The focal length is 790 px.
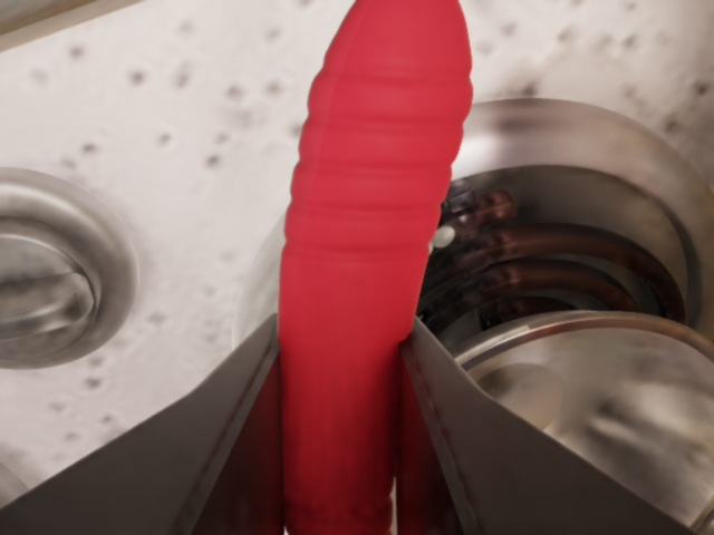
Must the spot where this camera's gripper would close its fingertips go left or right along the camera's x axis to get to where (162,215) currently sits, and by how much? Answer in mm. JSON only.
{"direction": "left", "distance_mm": 43}

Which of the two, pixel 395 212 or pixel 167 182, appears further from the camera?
pixel 167 182

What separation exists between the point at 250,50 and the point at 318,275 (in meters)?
0.090

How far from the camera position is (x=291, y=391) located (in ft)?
0.297

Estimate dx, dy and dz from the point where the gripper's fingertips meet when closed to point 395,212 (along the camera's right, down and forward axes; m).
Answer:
(0.005, -0.018, -0.019)

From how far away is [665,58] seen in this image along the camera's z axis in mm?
180

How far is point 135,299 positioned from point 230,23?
7.0 centimetres

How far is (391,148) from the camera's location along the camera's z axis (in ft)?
0.271

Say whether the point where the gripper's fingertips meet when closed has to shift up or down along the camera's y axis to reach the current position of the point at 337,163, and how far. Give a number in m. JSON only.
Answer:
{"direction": "up", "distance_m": 0.023}

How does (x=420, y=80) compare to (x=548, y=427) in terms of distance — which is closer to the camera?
(x=420, y=80)

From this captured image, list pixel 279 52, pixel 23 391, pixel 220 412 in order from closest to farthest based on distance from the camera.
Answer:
1. pixel 220 412
2. pixel 279 52
3. pixel 23 391

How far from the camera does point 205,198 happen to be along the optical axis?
0.589 ft

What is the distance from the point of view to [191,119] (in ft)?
0.551

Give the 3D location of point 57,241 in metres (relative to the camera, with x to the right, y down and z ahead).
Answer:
(-0.064, -0.006, 0.168)

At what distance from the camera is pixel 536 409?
0.210m

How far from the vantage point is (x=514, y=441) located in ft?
0.213

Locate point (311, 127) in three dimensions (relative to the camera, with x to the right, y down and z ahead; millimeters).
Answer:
(-5, -15, 83)

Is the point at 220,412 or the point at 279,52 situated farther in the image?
the point at 279,52

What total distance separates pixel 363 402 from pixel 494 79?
10.6 cm

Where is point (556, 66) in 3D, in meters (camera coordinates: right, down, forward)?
(0.045, -0.045, 0.176)

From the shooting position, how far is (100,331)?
7.40 inches

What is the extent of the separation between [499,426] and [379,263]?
1.01 inches

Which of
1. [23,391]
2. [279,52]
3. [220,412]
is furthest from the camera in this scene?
[23,391]

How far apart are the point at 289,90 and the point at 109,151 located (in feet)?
0.133

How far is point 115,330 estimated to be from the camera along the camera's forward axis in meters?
0.190

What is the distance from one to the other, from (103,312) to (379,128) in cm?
12.3

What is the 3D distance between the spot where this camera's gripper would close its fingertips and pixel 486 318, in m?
0.098
